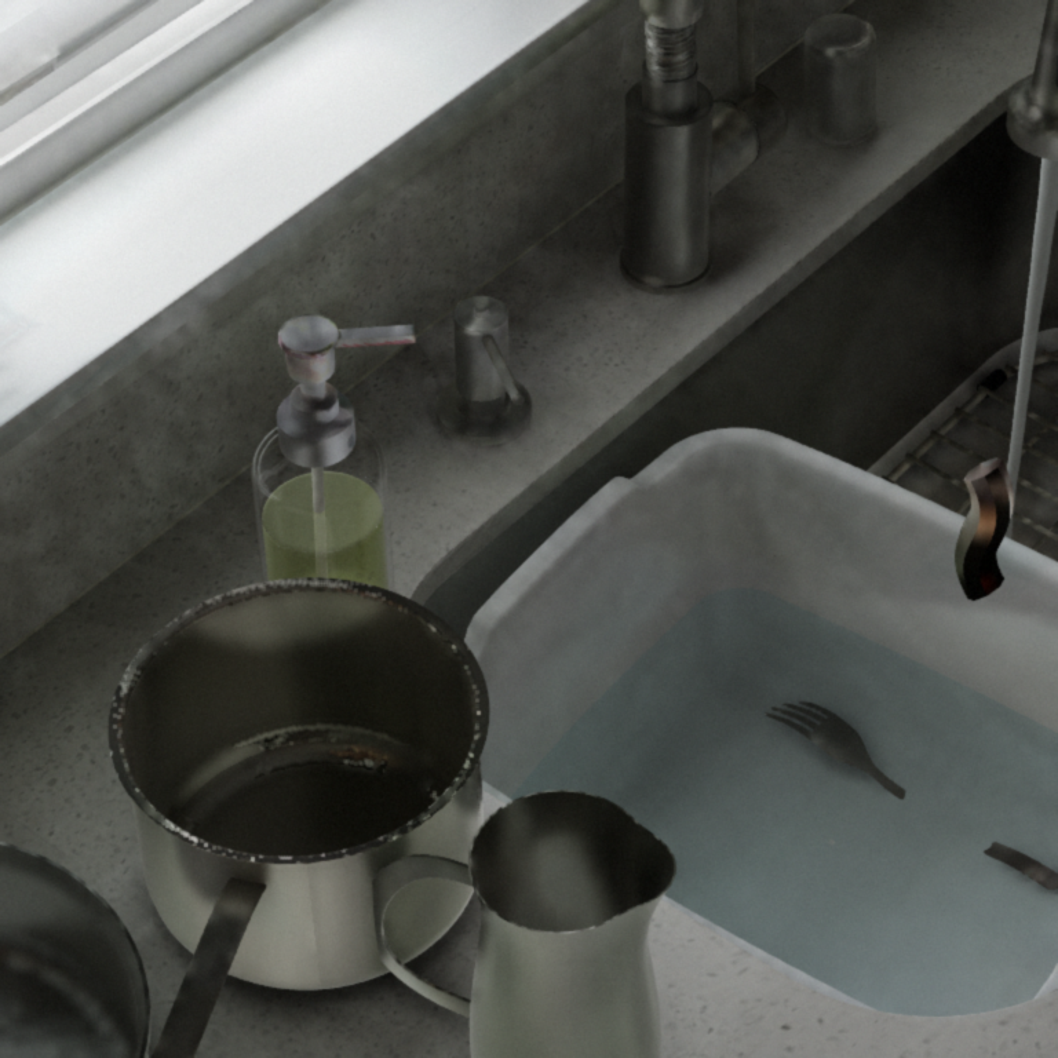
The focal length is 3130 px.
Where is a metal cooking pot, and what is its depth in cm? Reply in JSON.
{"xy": [318, 715], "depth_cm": 151.7}
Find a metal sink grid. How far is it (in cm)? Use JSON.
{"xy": [993, 385], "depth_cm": 202.2}
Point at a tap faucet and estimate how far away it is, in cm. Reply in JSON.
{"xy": [656, 256], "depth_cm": 174.9}
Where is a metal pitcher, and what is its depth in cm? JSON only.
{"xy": [587, 995], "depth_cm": 127.8}
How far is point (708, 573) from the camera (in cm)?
177.8
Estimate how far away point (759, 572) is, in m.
1.781
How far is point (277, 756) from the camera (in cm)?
151.9
